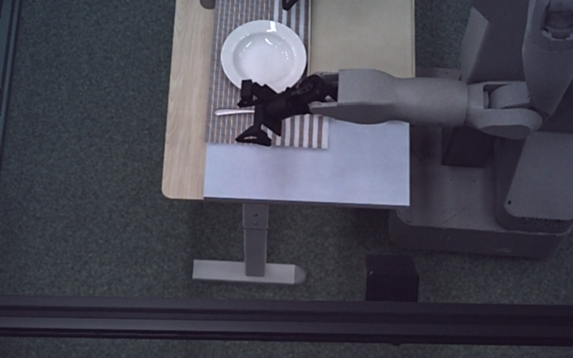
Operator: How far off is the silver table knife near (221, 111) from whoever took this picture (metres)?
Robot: 2.97 metres
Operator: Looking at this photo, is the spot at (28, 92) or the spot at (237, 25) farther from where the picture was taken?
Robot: the spot at (28, 92)
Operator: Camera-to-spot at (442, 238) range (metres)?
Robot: 3.43 metres
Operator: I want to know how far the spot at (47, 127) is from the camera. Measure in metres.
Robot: 3.71 metres
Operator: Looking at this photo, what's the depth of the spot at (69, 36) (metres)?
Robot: 3.83 metres
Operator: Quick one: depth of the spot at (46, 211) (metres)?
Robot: 3.60 metres
